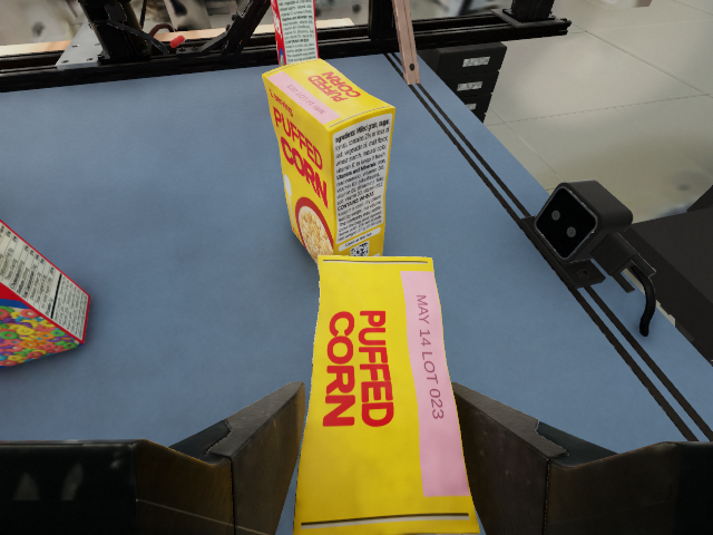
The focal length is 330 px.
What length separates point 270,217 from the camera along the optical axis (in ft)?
0.977

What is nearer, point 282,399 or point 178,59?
point 282,399

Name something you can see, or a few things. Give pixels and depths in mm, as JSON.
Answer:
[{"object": "yellow cereal box", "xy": [369, 304], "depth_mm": 99}]

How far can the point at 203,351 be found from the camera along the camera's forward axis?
0.220 meters

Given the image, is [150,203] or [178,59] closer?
[150,203]

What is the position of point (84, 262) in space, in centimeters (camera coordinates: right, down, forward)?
(-21.6, -0.4, 26.5)

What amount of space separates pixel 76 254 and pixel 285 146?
202 millimetres

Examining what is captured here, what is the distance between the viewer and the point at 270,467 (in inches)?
2.88

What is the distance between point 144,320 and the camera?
23.4 centimetres

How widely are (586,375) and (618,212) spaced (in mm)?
110

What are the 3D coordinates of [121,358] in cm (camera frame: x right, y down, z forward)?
(-15.2, 5.9, 21.7)

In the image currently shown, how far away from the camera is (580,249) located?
0.236 metres

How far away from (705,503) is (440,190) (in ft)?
1.008

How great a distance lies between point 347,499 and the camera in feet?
0.232

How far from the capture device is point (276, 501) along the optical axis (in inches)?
3.04

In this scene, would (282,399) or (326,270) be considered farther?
(326,270)

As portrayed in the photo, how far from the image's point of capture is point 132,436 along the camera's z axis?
0.619 feet

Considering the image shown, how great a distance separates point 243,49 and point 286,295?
16.74 inches
